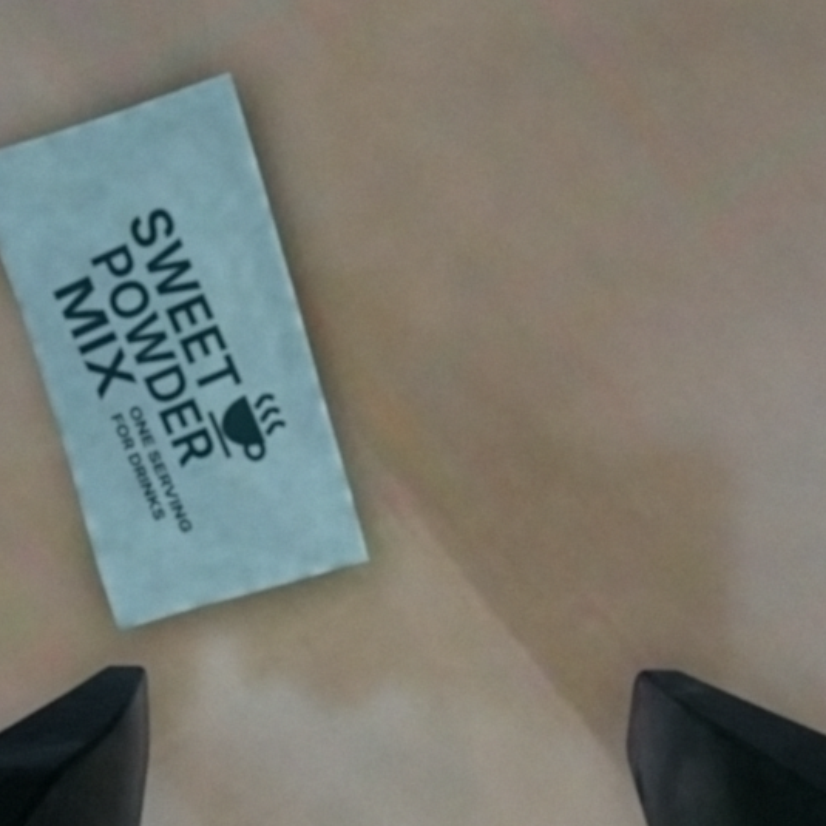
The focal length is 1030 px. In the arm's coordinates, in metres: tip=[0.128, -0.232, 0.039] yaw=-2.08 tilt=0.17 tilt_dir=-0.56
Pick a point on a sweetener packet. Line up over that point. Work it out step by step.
Sweetener packet: at (147, 383)
Going straight down, the gripper lands at: (380, 646)
Error right in the image: about -0.029 m
Error up in the image: about 0.034 m
Image right, in the arm's axes = (cos(yaw), sin(yaw)) = (cos(-2.08), sin(-2.08)) = (-0.487, -0.873)
Image up, in the arm's axes = (-sin(yaw), cos(yaw)) = (0.873, -0.487)
Move = error right * image right + error up * image up = -0.029 * (-0.487, -0.873) + 0.034 * (0.873, -0.487) = (0.044, 0.009) m
Target = tip + move = (0.128, -0.232) + (0.044, 0.009) = (0.172, -0.223) m
Length of the move = sqrt(0.044^2 + 0.009^2) = 0.045 m
Lined up already (within 0.02 m)? 0.045 >= 0.02, so no
